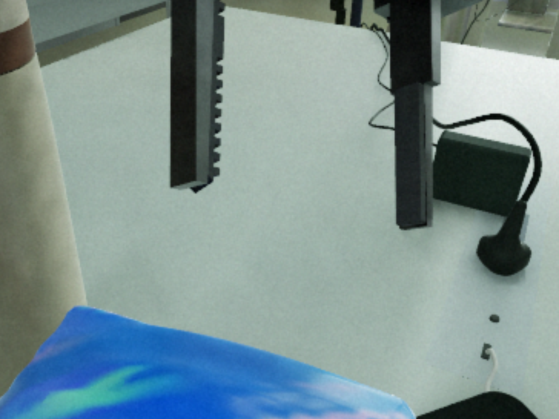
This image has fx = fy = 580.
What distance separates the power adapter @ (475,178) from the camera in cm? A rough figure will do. About 49 cm.
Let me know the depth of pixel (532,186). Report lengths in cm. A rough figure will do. I'd estimate 42 cm.
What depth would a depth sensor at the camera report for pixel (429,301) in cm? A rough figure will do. About 40 cm.
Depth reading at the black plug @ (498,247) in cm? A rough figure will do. Close to 43 cm.
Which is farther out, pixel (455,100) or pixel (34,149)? The more distant is pixel (455,100).
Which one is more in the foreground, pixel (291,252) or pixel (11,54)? Pretty sure it's pixel (11,54).
